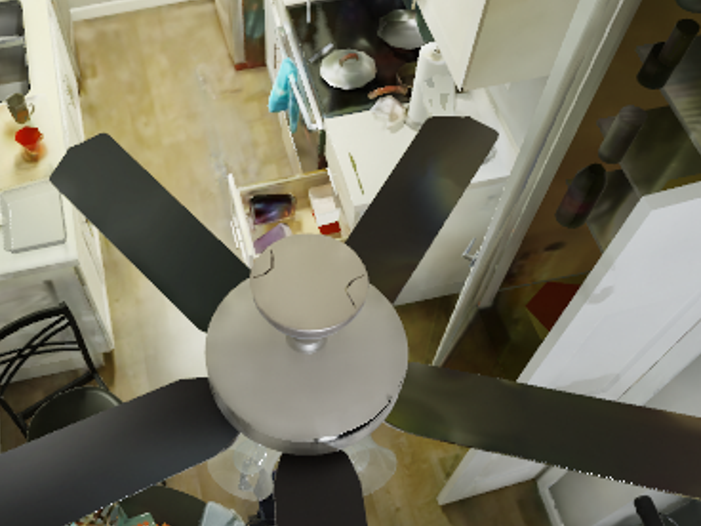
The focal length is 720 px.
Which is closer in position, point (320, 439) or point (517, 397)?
point (320, 439)

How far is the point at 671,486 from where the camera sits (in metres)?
1.075

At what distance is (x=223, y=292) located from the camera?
1.184 metres

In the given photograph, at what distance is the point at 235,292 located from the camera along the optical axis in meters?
1.070

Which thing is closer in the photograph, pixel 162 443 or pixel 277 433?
pixel 277 433

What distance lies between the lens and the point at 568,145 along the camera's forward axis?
289.6cm

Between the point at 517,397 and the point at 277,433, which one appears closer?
the point at 277,433

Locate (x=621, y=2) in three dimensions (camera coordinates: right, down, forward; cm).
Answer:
(75.9, -72.8, 238.0)

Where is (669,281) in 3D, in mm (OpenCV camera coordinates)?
(722, 57, 1817)

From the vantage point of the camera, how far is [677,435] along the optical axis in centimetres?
114.2

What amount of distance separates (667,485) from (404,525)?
218.8 cm

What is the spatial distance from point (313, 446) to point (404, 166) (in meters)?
0.624

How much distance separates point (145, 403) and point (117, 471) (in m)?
0.112

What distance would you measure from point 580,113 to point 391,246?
169.0 centimetres

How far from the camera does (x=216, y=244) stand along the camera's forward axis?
1229 mm

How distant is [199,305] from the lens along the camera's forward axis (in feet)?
3.857

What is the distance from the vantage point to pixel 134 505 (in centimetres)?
231.6

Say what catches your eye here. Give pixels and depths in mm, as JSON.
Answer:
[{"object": "black chair", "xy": [77, 404], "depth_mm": 2786}]
